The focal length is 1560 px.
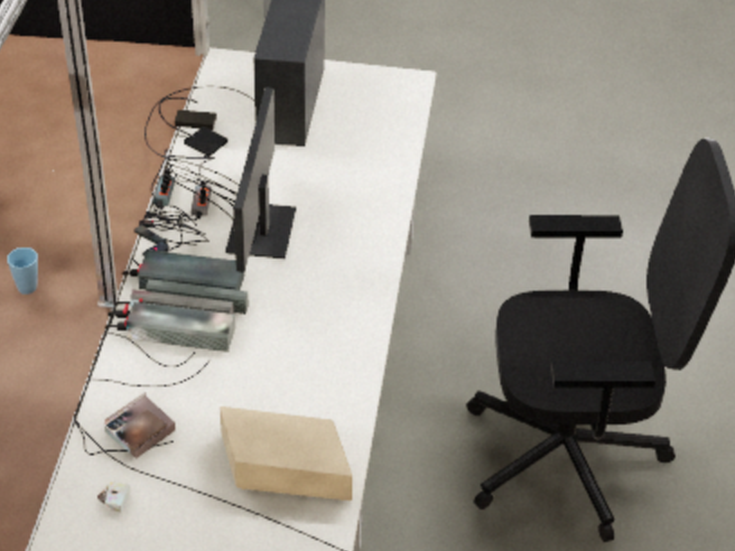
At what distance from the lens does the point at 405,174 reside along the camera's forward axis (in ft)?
15.083

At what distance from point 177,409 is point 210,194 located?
2.650ft

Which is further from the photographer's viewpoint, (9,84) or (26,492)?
(9,84)

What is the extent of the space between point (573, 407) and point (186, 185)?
1281 millimetres

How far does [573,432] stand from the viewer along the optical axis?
4642 millimetres

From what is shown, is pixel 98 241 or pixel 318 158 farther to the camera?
pixel 318 158

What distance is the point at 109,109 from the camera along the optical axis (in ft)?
15.722

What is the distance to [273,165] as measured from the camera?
461.4 centimetres

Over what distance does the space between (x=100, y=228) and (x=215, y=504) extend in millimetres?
790

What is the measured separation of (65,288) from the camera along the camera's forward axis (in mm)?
4209

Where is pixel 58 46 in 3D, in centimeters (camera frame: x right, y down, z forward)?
(-100.1, -74.3, 503.0)

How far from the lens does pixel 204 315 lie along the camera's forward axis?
4.067 m

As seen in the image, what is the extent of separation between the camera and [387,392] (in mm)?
4934

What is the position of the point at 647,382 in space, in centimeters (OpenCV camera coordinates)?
(72.2, 27.5, 404.9)

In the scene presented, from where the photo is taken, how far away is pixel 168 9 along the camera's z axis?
4941 mm

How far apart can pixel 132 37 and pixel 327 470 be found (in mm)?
1967

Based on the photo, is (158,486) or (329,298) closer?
(158,486)
